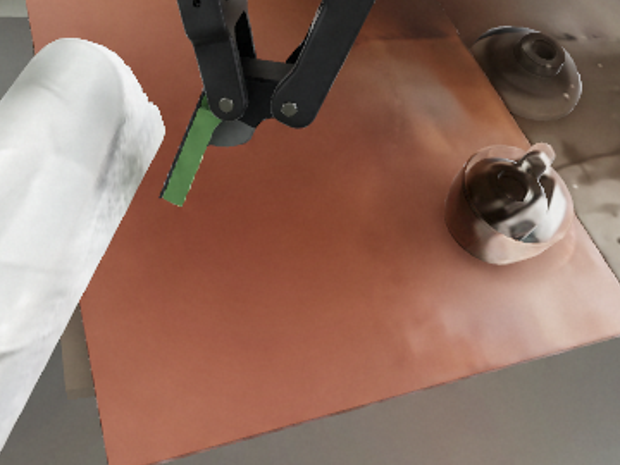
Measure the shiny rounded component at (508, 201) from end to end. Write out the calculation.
True size ≈ 12.4 cm
Endpoints: (446, 222), (564, 183)
Size in the image = √((564 - 446)² + (222 - 183)²) = 124 px
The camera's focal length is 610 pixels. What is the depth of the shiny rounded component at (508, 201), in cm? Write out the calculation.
Depth = focal length · true size / size in the image = 610 · 12.4 / 124 = 61.0 cm
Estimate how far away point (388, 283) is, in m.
0.582
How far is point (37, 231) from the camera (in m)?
0.178
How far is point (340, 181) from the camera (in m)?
0.622
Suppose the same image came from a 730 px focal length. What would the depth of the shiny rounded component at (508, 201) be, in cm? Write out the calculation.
Depth = focal length · true size / size in the image = 730 · 12.4 / 124 = 73.0 cm
